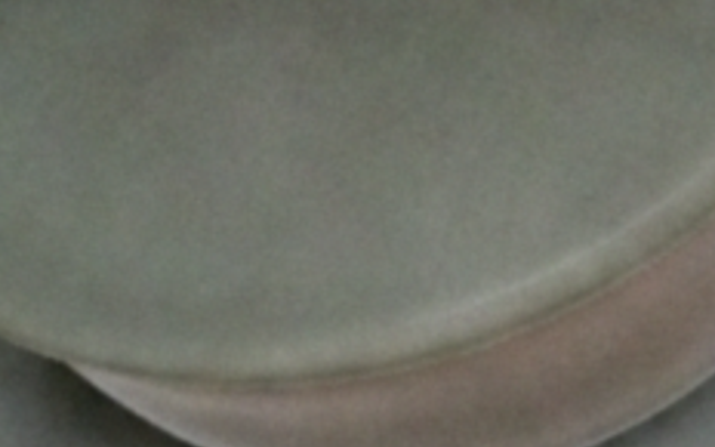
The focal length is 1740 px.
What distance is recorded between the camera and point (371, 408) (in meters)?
0.15

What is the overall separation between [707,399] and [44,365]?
7.8 cm

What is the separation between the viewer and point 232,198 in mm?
142

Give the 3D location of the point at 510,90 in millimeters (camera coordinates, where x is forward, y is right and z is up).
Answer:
(140, 12, 11)

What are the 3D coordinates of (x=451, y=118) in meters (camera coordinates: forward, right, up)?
(0.140, 0.008, 0.008)

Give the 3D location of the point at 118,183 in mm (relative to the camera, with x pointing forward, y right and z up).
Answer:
(146, -20, 3)

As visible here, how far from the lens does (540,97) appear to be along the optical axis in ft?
0.46

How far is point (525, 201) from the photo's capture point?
13.6 cm

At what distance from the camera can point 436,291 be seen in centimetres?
13.5

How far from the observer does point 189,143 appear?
0.477 feet

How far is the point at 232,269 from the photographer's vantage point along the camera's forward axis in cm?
14.0

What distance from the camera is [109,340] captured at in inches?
5.54

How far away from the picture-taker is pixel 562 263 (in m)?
0.13
